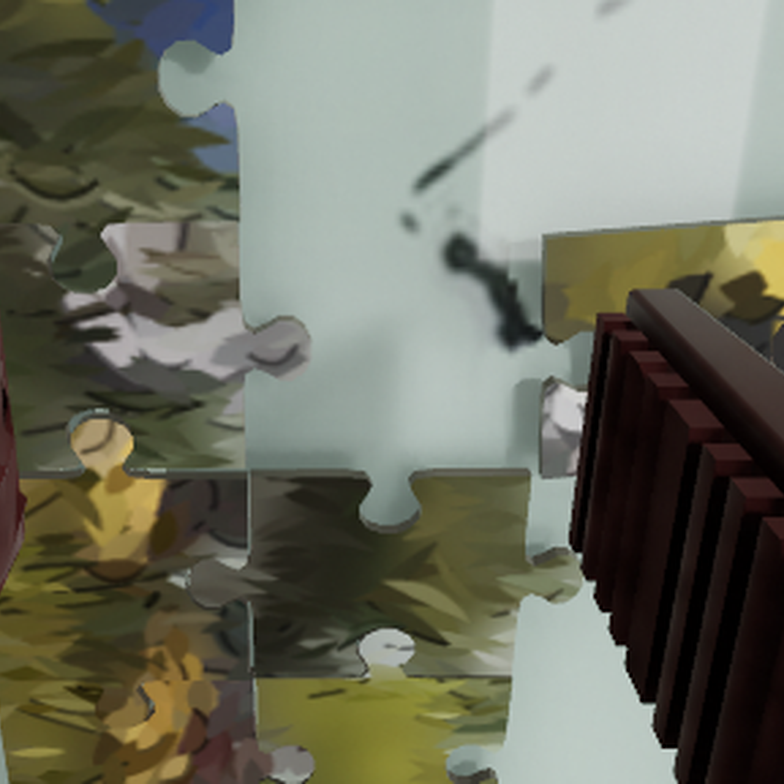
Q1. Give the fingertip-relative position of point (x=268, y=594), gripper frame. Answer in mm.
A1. Left by 4 mm / down by 35 mm / forward by 26 mm

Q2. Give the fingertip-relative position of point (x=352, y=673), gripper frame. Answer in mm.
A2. Right by 6 mm / down by 46 mm / forward by 27 mm

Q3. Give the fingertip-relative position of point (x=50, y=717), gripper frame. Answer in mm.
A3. Left by 31 mm / down by 52 mm / forward by 26 mm

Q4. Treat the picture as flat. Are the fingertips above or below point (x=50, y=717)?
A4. Above

